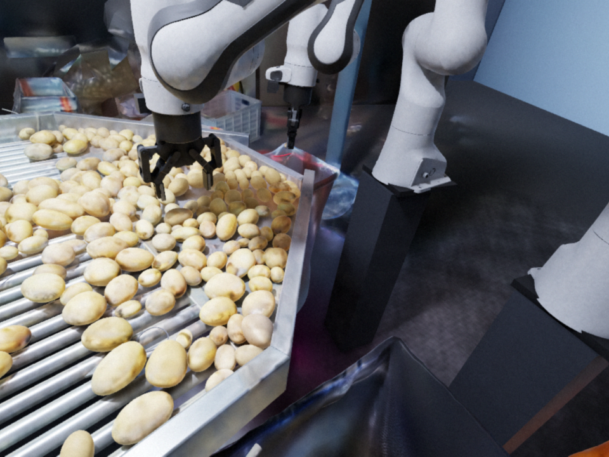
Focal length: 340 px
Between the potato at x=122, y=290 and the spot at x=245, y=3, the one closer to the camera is the spot at x=245, y=3.
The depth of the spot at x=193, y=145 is 568mm.
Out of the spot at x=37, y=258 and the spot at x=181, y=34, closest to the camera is the spot at x=181, y=34.
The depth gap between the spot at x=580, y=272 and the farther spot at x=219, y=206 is 130mm.
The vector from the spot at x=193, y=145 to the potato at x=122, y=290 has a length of 263mm.
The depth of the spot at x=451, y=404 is 492mm.
